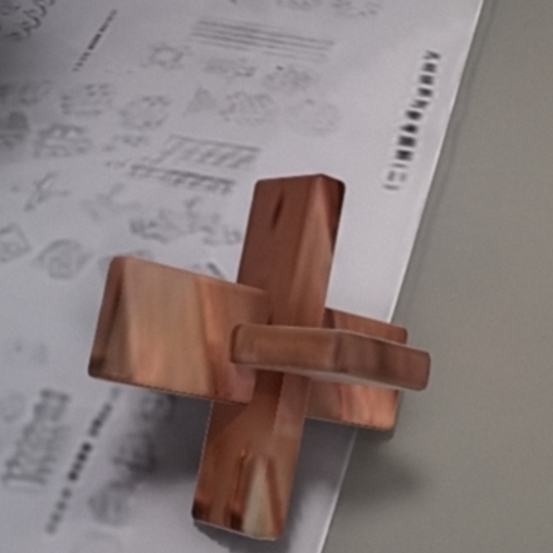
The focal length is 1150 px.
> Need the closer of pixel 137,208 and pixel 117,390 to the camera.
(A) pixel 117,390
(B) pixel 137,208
(A)
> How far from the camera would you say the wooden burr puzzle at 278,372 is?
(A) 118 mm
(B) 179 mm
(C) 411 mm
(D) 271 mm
(D)
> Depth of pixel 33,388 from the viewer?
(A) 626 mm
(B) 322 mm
(B)
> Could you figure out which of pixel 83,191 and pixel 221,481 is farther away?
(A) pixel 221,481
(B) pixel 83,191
(B)
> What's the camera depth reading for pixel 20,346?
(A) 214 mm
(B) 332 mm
(B)
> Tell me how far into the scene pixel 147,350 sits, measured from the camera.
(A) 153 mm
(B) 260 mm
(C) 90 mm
(B)
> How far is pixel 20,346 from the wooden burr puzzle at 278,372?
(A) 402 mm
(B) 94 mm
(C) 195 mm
(B)
